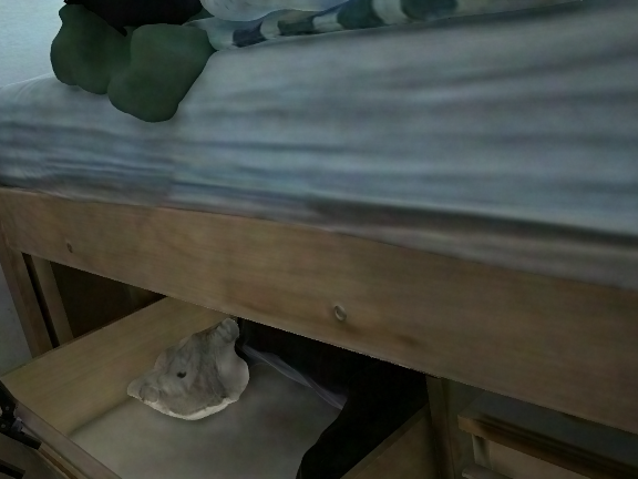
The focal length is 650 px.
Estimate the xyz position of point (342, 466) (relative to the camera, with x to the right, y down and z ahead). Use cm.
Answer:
(2.4, 23.2, 66.3)

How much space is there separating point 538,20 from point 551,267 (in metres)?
0.14

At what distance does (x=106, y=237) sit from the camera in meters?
0.79

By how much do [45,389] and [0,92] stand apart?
0.46m

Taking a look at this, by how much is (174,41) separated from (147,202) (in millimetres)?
186

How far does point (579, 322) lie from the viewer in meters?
0.38

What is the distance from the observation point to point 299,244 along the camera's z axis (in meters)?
0.54

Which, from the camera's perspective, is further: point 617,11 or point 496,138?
point 496,138

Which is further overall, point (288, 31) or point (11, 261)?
point (11, 261)

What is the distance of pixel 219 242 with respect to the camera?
0.62 metres

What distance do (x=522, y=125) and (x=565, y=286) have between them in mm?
97

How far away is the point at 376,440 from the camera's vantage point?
688 mm

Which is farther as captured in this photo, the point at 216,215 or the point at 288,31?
the point at 216,215

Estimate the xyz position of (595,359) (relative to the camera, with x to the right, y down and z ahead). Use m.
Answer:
(0.161, 0.070, 0.385)

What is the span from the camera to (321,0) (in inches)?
19.13

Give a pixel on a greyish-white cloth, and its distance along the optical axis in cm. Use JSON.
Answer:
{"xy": [184, 383], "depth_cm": 100.3}

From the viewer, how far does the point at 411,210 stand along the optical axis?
43.1 centimetres

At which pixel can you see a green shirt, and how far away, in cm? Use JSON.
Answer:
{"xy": [86, 40], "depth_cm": 68.0}

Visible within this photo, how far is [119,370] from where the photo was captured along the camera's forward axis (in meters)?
1.06
